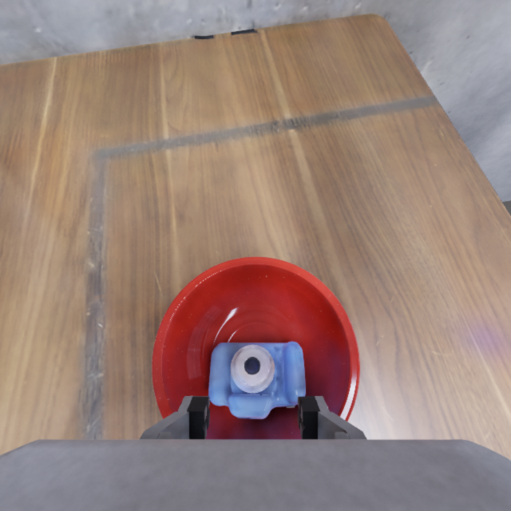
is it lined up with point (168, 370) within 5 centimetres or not No
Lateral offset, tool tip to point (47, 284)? Left: 22.5 centimetres
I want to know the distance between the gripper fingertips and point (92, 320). 20.3 centimetres
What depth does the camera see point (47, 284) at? 29.3 centimetres
